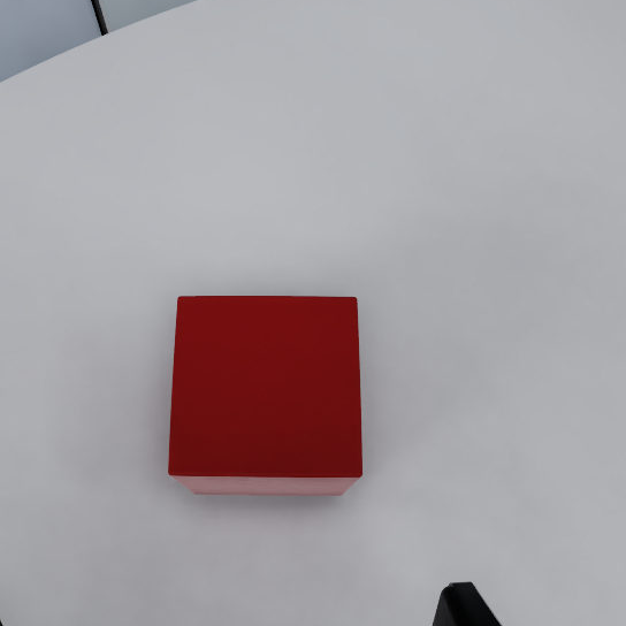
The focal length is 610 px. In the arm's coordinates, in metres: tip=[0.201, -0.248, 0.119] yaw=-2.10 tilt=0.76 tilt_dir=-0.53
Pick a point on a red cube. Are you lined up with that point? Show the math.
Red cube: pixel (291, 383)
Spot straight below the gripper: (233, 594)
Error right in the image ≈ 0.017 m
Error up in the image ≈ 0.054 m
Image right, in the arm's axes = (cos(yaw), sin(yaw)) = (cos(-2.10), sin(-2.10)) = (-0.505, -0.863)
Image up, in the arm's axes = (-sin(yaw), cos(yaw)) = (0.863, -0.505)
Move = error right * image right + error up * image up = 0.017 * (-0.505, -0.863) + 0.054 * (0.863, -0.505) = (0.038, -0.042) m
Goal = tip + move = (0.201, -0.248) + (0.038, -0.042) = (0.239, -0.290) m
Distance to move = sqrt(0.038^2 + (-0.042)^2) = 0.057 m
Lined up (within 0.02 m)? 0.057 >= 0.02, so no
